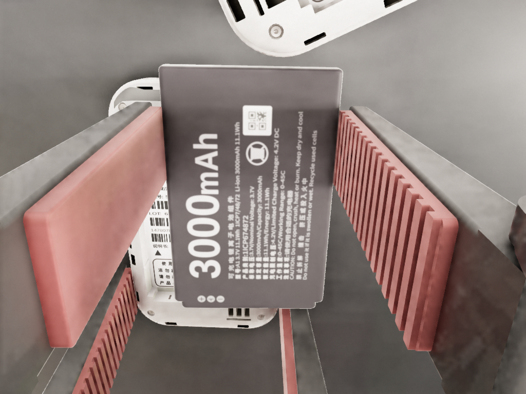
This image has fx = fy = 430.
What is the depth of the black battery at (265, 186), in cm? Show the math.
True size ≈ 4.8 cm
Edges: (166, 185), (332, 187)
Apparent size = √((332 - 166)² + (187 - 185)²) = 166 px
Distance = focal length · true size / apparent size = 430 · 4.8 / 166 = 12.4 cm
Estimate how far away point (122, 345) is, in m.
0.171
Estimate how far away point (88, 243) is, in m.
0.066
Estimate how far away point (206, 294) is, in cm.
13.9
